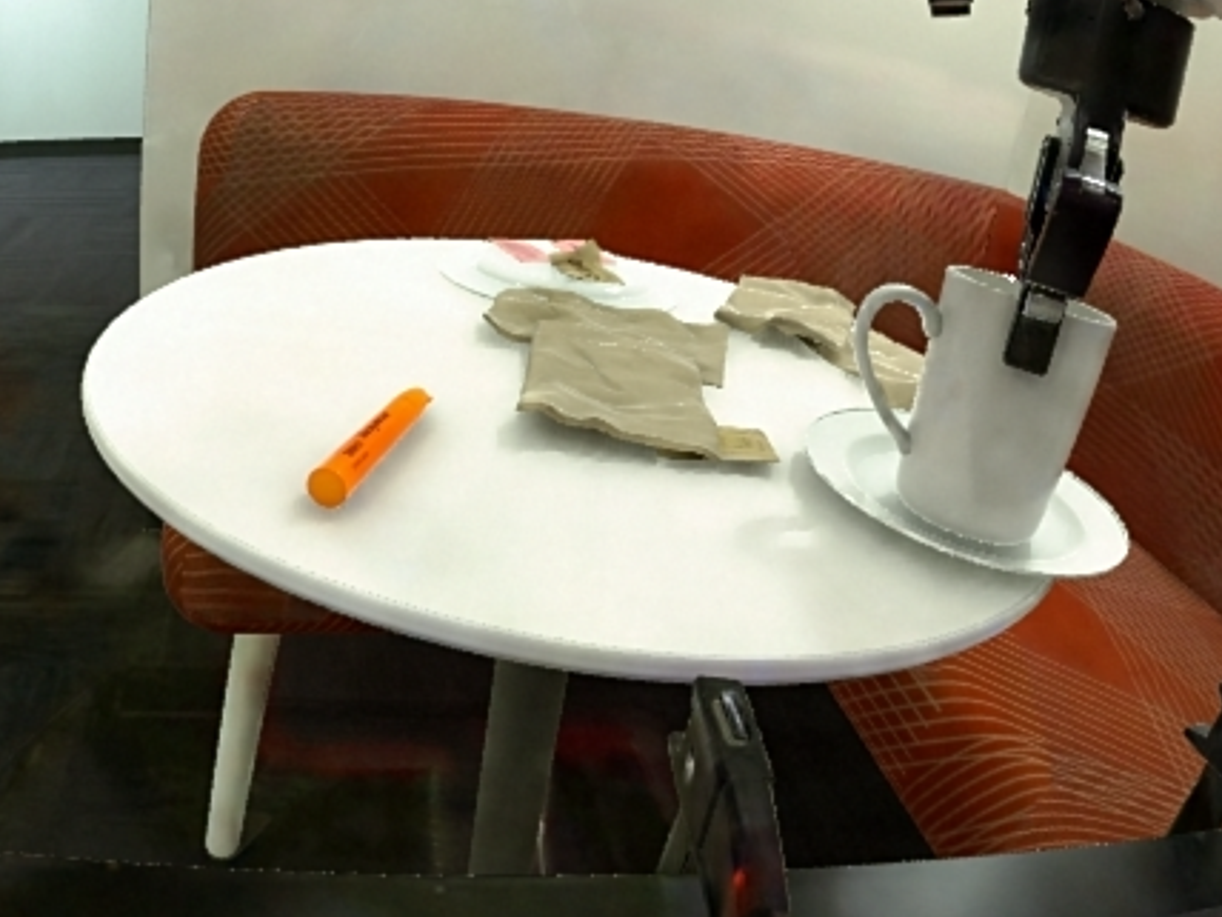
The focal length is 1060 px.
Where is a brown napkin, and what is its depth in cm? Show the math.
Position in the image: (638, 392)
Edges: (528, 363), (707, 408)
Size in pixels = sqrt((707 - 528)^2 + (408 - 363)^2) = 185 px
Physical size: about 10.7 cm
Distance from the camera = focal length * physical size / size in pixels = 1060 * 10.7 / 185 = 61.3 cm
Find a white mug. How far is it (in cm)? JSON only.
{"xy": [983, 469], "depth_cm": 47.6}
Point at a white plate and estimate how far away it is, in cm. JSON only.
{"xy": [481, 278], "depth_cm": 76.0}
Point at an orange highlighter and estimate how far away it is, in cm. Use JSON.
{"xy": [386, 421], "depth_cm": 49.0}
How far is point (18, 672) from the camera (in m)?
1.443
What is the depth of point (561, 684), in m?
0.759
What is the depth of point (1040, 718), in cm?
84.1
